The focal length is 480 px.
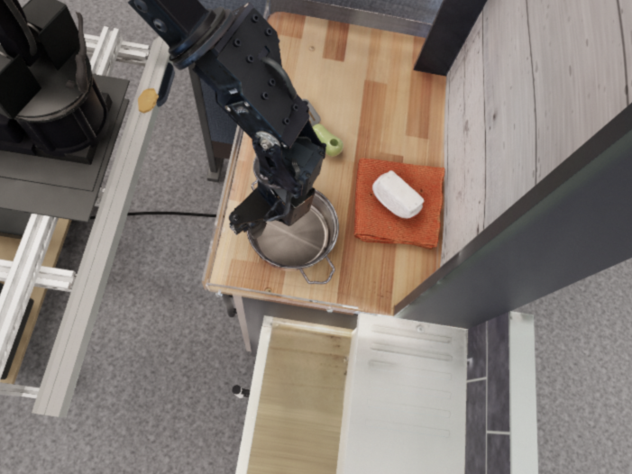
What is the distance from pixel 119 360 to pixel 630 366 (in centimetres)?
118.6

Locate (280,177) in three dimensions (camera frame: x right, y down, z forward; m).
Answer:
(-0.027, -0.046, 0.369)

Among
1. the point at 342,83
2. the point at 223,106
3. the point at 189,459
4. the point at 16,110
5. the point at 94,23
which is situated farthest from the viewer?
the point at 94,23

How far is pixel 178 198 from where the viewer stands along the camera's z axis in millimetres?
1190

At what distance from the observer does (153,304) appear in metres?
1.094

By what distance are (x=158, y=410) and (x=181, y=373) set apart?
0.086 m

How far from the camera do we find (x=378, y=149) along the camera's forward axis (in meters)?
0.596

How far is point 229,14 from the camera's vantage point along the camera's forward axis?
0.944ft

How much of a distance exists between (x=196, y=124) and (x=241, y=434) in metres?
0.772

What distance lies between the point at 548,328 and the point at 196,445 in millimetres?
855

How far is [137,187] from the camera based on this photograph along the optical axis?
1.189m

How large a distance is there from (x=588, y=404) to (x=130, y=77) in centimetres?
140.4

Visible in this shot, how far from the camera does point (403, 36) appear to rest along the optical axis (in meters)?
0.664

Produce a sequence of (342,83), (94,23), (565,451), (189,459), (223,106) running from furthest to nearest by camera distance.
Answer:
(94,23) > (565,451) > (189,459) > (342,83) > (223,106)

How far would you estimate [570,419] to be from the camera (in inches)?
43.26

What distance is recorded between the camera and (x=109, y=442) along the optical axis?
98.7 centimetres

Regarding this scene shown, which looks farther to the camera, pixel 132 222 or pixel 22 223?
pixel 132 222

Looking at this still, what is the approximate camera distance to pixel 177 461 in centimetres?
98.7

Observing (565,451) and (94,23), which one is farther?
(94,23)

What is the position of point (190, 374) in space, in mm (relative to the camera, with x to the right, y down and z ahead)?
(-273, 299, 1049)

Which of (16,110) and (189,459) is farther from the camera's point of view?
(189,459)

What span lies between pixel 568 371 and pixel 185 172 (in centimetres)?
104.5

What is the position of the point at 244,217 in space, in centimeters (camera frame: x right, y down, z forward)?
(-6.3, -1.7, 42.9)
